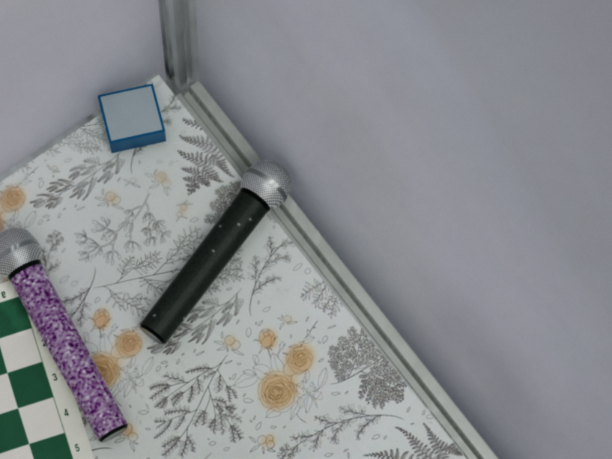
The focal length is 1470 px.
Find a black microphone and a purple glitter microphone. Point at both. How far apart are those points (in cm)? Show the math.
Black microphone: pixel (256, 192), depth ≈ 154.7 cm
Purple glitter microphone: pixel (81, 368), depth ≈ 148.3 cm
Difference in the image plane ≈ 25.1 cm
Depth difference = 154.7 − 148.3 = 6.4 cm
Total distance = √(difference in the image plane² + depth difference²) = √(25.1² + 6.4²) = 25.9 cm
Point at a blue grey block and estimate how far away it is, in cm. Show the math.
Pixel: (129, 129)
Edges: (125, 89), (138, 147)
Span in the image = √((138 − 125)² + (147 − 89)²) = 59 px
True span ≈ 6.5 cm
Distance = focal length × true span ÷ span in the image = 1470 × 6.5 ÷ 59 = 161.9 cm
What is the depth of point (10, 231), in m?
1.523
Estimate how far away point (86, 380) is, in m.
1.479
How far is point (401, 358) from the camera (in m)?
1.562
